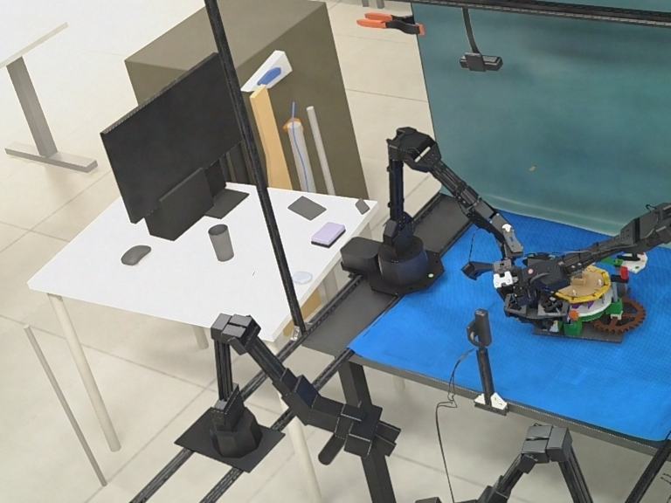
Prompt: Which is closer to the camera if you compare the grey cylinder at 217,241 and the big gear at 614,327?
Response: The big gear

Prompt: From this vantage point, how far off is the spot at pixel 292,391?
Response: 9 feet

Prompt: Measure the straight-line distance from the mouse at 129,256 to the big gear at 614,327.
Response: 5 feet

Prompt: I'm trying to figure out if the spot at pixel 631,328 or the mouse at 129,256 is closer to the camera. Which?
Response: The spot at pixel 631,328

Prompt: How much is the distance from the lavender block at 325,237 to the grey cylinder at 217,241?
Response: 1 foot

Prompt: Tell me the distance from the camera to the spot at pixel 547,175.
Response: 11 feet

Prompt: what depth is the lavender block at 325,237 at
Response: 12 feet

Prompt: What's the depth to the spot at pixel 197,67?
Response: 13 feet

